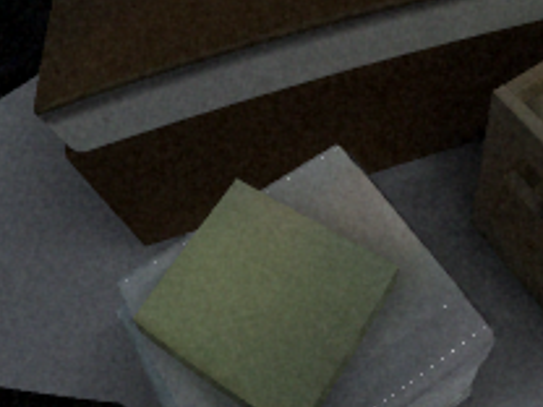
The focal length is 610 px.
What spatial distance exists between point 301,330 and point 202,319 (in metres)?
0.038

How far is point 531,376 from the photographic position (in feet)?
1.084

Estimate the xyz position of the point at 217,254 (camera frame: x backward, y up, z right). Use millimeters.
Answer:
(-238, -20, -21)

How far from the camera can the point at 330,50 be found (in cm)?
30.6

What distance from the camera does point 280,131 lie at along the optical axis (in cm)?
35.3

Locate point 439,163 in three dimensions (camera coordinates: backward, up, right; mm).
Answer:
(-415, 28, 119)

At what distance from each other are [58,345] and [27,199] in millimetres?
132

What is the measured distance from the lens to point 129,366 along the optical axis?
0.386 meters

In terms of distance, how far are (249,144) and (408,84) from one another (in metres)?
0.100

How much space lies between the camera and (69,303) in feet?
1.368

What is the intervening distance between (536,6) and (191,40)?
19.2cm

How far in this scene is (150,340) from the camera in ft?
0.790

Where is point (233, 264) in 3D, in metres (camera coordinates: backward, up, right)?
(-0.234, -0.024, -0.015)

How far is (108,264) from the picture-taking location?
1.399 feet

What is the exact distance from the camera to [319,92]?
331 mm

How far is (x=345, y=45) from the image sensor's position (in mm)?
306
